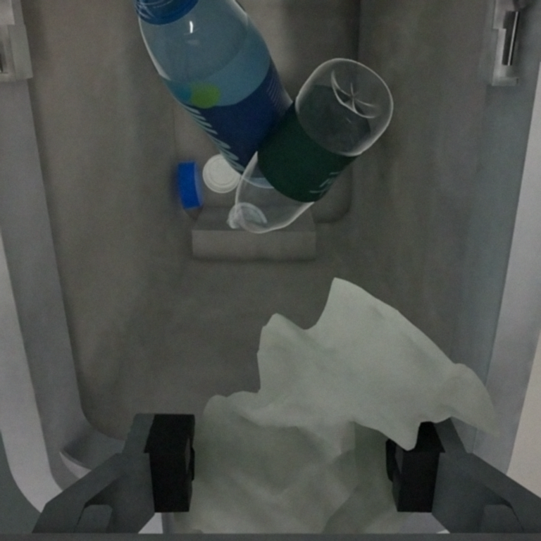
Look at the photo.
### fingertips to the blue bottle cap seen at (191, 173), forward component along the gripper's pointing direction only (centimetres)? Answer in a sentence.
The gripper's remaining advance to be level with the blue bottle cap seen at (191, 173) is 34.9 cm.

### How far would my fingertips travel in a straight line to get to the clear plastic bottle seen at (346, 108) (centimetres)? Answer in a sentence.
The gap between the jaw tips and the clear plastic bottle seen at (346, 108) is about 22.0 cm.

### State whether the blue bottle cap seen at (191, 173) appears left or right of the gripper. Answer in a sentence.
With respect to the fingers, the blue bottle cap seen at (191, 173) is located on the left.

